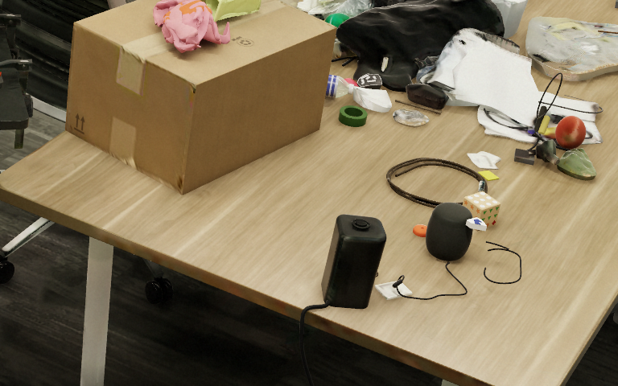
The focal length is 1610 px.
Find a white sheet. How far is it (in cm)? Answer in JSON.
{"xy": [488, 79], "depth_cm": 392.9}
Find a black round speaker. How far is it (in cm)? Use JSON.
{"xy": [452, 232], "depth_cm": 323.8}
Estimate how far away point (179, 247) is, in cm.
319.1
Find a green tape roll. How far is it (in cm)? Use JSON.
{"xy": [360, 113], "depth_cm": 375.8}
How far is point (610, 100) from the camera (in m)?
4.044
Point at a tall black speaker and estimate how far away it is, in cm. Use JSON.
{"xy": [359, 260], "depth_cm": 303.4}
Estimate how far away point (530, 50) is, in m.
4.162
